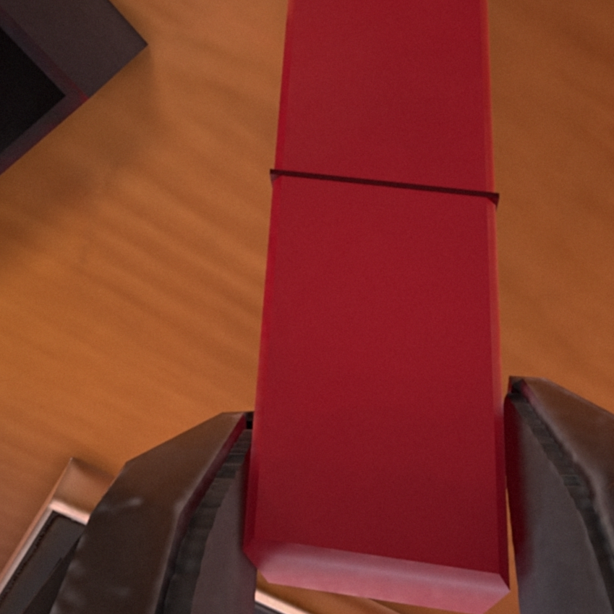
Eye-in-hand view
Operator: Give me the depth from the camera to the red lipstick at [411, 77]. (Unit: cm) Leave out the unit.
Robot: 9
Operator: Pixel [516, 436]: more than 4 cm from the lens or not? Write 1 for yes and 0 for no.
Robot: 1
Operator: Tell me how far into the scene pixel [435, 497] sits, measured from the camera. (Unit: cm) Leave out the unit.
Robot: 7
